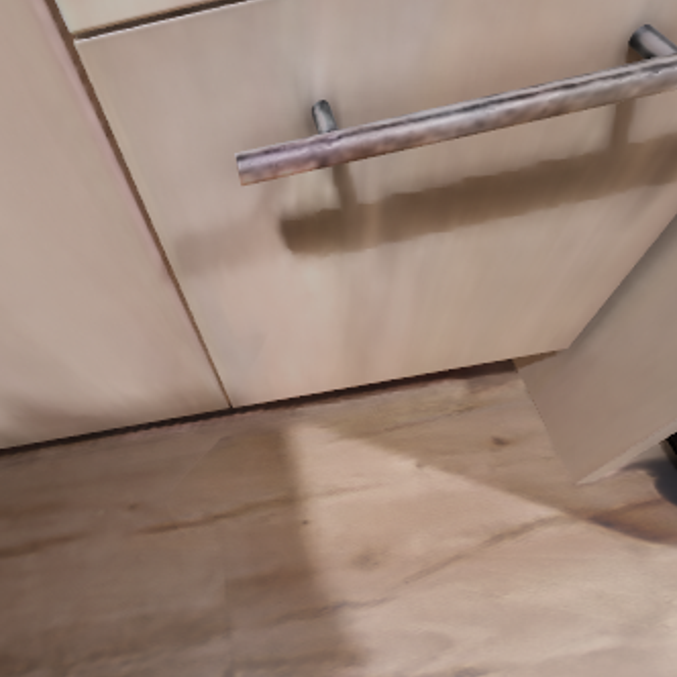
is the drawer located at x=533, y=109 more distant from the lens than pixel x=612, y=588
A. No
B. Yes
A.
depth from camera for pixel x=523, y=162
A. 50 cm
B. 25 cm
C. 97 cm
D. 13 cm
B.
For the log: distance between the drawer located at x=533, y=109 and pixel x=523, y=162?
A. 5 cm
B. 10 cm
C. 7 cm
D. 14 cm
C.
